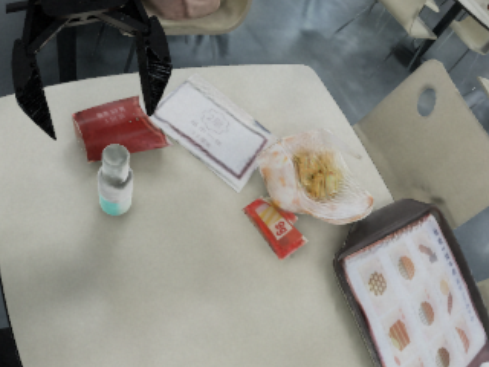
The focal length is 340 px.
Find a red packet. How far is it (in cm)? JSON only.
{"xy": [268, 217], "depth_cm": 44.4}
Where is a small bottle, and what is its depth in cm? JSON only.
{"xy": [110, 202], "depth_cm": 36.8}
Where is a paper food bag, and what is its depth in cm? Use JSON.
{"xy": [277, 164], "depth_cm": 43.3}
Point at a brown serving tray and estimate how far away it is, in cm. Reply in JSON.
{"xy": [398, 220], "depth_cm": 48.9}
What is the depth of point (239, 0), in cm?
113.3
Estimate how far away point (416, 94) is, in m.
0.676
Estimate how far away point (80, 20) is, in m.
0.285
